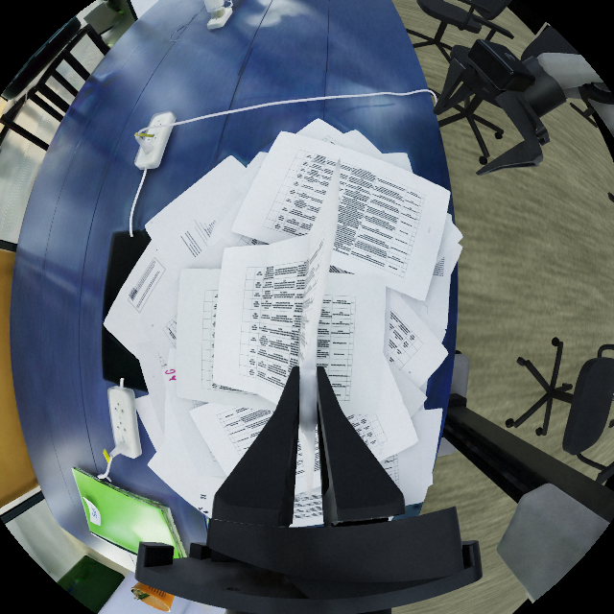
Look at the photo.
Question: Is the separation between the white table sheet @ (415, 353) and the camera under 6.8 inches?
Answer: No.

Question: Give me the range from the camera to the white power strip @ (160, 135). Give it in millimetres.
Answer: 387

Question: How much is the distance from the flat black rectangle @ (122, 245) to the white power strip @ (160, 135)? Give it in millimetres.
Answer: 240

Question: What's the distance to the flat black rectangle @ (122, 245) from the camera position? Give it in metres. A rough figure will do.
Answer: 0.40

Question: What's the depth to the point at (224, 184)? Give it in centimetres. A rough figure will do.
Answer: 40

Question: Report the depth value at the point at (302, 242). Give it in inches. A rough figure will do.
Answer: 12

